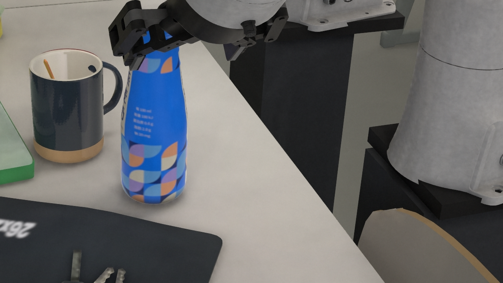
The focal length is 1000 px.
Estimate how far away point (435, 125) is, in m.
1.053
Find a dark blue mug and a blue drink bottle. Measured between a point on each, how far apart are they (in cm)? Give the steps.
Dark blue mug: at (77, 90), depth ≈ 105.0 cm
Blue drink bottle: at (158, 161), depth ≈ 100.2 cm
Offset in the image plane ≈ 11.5 cm
Depth offset = 105.0 − 100.2 = 4.8 cm
Total distance = √(offset in the image plane² + depth offset²) = √(11.5² + 4.8²) = 12.5 cm
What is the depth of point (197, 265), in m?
0.944
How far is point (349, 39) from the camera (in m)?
1.475
